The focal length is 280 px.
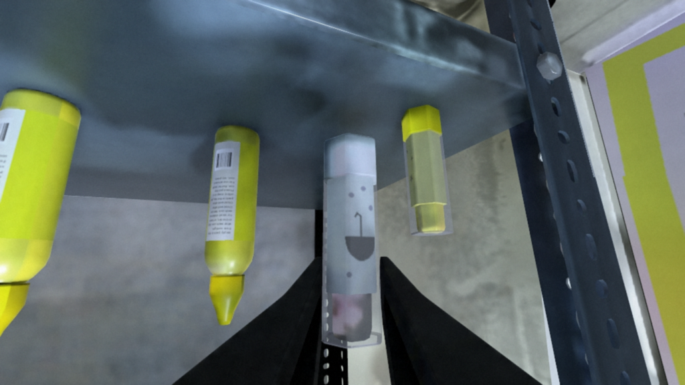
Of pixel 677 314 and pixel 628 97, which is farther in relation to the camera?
pixel 628 97

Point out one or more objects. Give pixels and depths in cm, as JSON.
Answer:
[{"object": "yellow glue stick", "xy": [418, 118], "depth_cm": 16.3}, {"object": "yellow glue bottle", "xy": [225, 212], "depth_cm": 16.6}, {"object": "white glue stick", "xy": [338, 152], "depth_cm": 10.7}]

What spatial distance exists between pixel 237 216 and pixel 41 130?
10.2cm

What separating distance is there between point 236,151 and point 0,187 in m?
0.10

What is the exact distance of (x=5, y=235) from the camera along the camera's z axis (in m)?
0.12

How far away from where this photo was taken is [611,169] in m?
1.35

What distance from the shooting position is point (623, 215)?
1294 mm

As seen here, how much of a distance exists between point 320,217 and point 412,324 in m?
0.43

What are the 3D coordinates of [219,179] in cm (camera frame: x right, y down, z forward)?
(-7.6, -0.8, 17.1)

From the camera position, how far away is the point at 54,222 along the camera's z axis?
142 mm

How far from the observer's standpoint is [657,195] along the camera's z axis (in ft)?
3.90

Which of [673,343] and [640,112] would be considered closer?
[673,343]

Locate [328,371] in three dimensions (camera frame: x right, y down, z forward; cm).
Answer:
(-2.2, 28.0, 43.3)

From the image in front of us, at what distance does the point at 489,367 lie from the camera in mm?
49

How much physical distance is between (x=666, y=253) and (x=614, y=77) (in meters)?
0.84

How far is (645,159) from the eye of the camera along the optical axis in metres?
1.23

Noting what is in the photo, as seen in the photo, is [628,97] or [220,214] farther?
[628,97]

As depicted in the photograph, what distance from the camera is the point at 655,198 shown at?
1195mm
